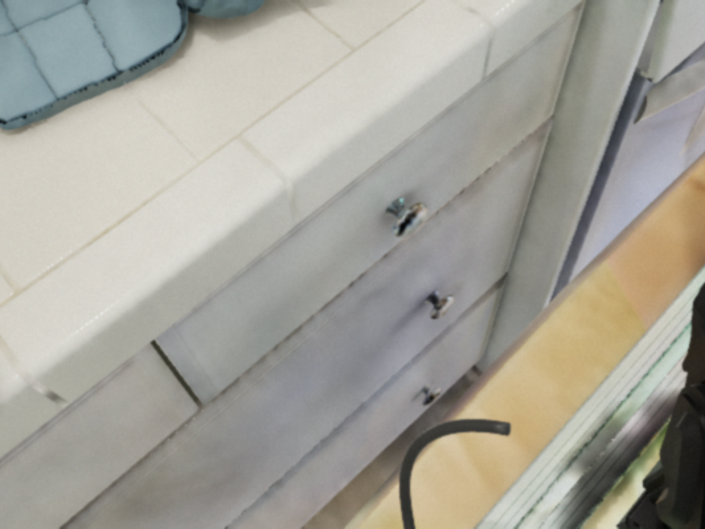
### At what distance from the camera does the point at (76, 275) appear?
392 mm

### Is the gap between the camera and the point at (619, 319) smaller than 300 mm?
Nope

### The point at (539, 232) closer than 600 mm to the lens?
Nope

